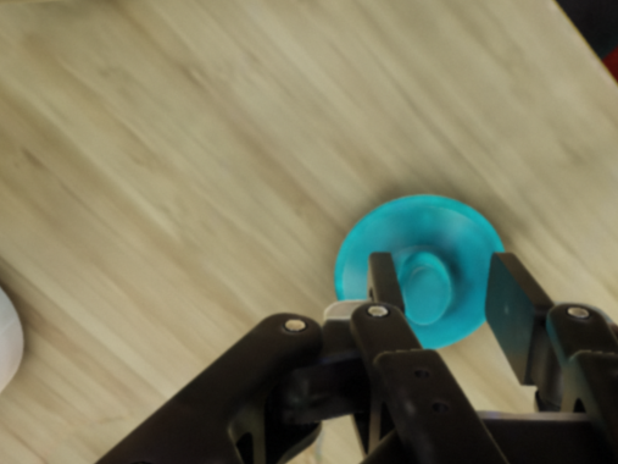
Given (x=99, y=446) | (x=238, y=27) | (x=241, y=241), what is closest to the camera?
(x=238, y=27)

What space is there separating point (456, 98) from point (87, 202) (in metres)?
0.128

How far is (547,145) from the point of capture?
182mm

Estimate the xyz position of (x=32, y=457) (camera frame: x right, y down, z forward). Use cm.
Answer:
(-11.4, 9.3, 23.6)

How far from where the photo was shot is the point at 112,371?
0.721 feet

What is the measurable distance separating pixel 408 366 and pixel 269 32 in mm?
117

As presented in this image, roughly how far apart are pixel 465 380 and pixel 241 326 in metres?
0.086

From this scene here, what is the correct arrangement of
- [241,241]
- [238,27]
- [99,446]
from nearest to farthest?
1. [238,27]
2. [241,241]
3. [99,446]

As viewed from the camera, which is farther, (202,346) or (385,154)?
(202,346)

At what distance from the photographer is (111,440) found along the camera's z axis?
231mm

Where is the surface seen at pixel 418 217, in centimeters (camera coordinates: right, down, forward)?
(3.5, -0.4, 17.9)

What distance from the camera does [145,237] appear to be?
7.87 inches

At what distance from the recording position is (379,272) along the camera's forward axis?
15.2cm

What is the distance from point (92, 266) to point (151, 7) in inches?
3.61

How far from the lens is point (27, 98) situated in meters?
0.185

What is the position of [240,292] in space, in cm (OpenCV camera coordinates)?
(-2.5, 2.2, 20.5)

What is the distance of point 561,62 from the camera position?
17.4 centimetres

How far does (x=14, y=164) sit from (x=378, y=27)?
0.129 m

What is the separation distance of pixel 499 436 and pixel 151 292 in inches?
5.74

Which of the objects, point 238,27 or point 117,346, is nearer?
point 238,27

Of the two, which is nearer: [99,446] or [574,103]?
[574,103]

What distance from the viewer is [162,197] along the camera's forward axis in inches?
7.65

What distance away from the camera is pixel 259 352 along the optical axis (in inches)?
4.37
